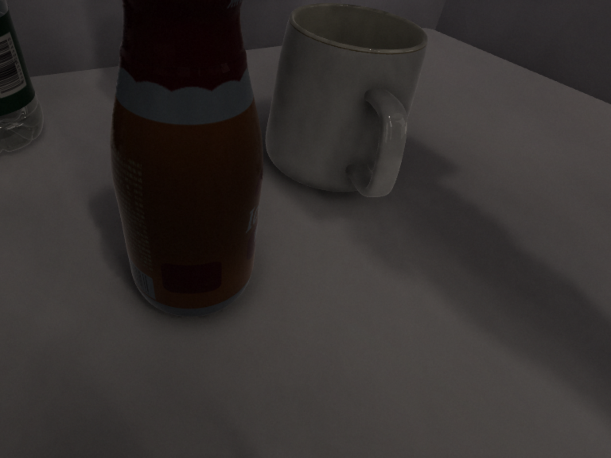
The 3D distance between the point at (304, 100) and the white mug at (368, 95) comes to 3.7 centimeters.
The camera's distance to the white mug at (368, 95) is greater than its distance to the brown drink bottle at (209, 207) by 8.3 centimeters.
The real-world distance between the point at (191, 416) and the brown drink bottle at (209, 207) is approximately 8.2 centimeters.
The point at (316, 447) has a depth from the camera of 15.3 centimeters.
The distance from the camera to the point at (304, 100) is 23.3 centimeters.
Looking through the camera, the point at (85, 206) is about 22.2 centimeters away.
When the point at (424, 143) and the point at (384, 289) are compared by distance to the camera, the closer is the point at (384, 289).
